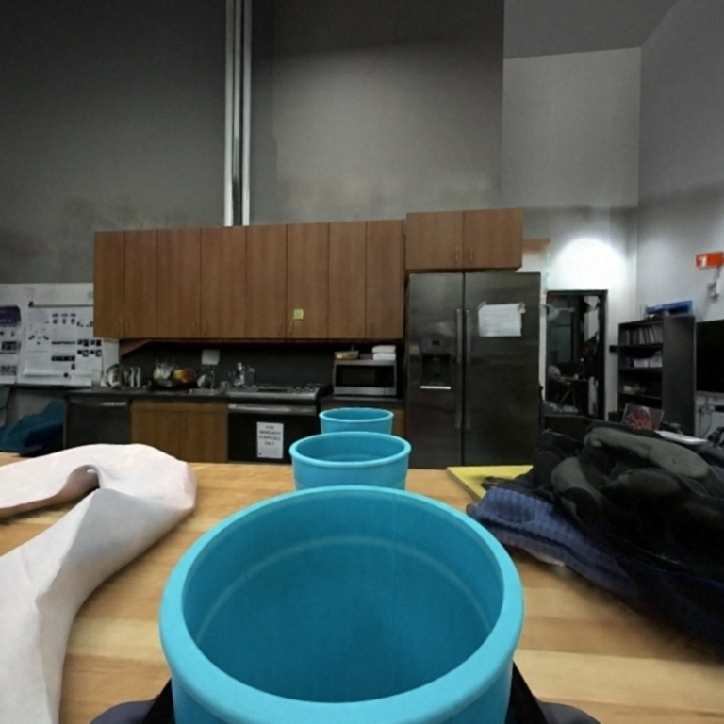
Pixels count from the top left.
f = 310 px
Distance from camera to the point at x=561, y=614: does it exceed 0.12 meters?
yep
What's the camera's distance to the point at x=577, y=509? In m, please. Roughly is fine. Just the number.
0.24
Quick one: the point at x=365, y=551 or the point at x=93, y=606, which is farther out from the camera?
point at x=93, y=606
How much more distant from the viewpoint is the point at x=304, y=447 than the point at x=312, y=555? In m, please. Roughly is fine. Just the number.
0.10
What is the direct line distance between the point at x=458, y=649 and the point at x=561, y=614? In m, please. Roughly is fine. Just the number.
0.19
